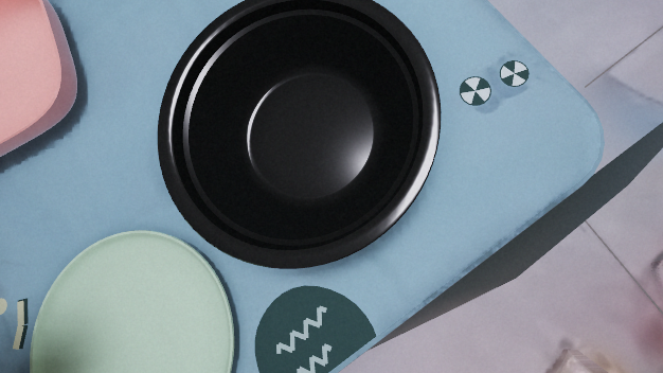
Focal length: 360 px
Query: How far is the spot at x=209, y=95 located from the black bowl at x=261, y=170?
Result: 5.7cm.
Query: Depth to the black bowl at x=261, y=170, please.
Result: 24.3cm.
Query: How distant is the spot at x=366, y=233 from the spot at x=121, y=254?
Result: 17.7cm.
Query: Okay, how far behind the spot at x=361, y=2 does the spot at x=282, y=136 sit?
Result: 4.9cm.
Query: How much further from the lens than the spot at x=366, y=233 is the spot at x=209, y=95?
Result: 4.6cm.
Query: I'm wondering how far the spot at x=361, y=2 is from the spot at x=65, y=337.
Result: 28.6cm.
Query: What's farther from the viewpoint: the spot at x=121, y=254 or the spot at x=227, y=199?
Result: The spot at x=121, y=254.
